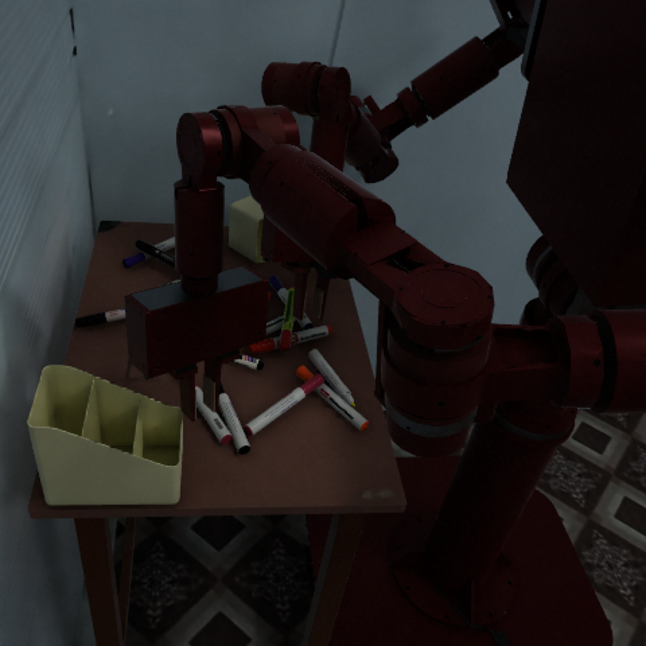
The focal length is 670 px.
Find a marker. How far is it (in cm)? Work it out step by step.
Location: (337, 401)
Edge pixels: (319, 386), (366, 427)
Size in the image = sqrt((366 - 319)^2 + (427 - 386)^2) = 62 px
True size ≈ 8.7 cm
Depth = focal length * true size / size in the image = 670 * 8.7 / 62 = 94.0 cm
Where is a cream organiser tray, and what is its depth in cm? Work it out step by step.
Location: (88, 416)
Edge pixels: (104, 379), (104, 504)
Size in the image = 504 - 379 = 125 px
True size ≈ 13.8 cm
Depth = focal length * true size / size in the image = 670 * 13.8 / 125 = 74.0 cm
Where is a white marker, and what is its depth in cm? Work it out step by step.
Location: (275, 409)
Edge pixels: (246, 432), (303, 390)
Size in the image = sqrt((303 - 246)^2 + (432 - 390)^2) = 71 px
True size ≈ 9.5 cm
Depth = focal length * true size / size in the image = 670 * 9.5 / 71 = 89.6 cm
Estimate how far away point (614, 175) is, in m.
0.675
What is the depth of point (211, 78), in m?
1.296
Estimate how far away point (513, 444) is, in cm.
101.6
